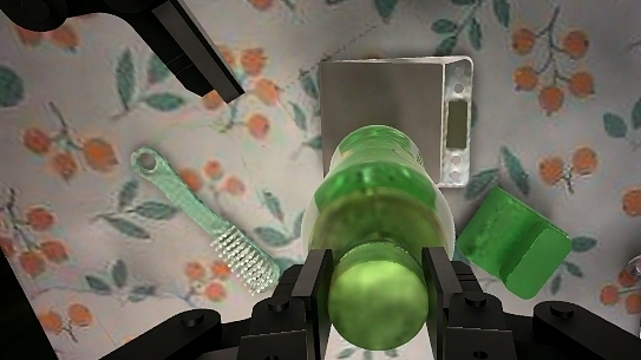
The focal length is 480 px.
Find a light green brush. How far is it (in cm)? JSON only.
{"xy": [252, 260], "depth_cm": 41.6}
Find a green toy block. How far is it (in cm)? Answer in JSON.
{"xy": [501, 240], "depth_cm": 38.7}
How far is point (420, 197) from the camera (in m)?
0.174
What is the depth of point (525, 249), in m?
0.370
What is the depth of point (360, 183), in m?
0.174
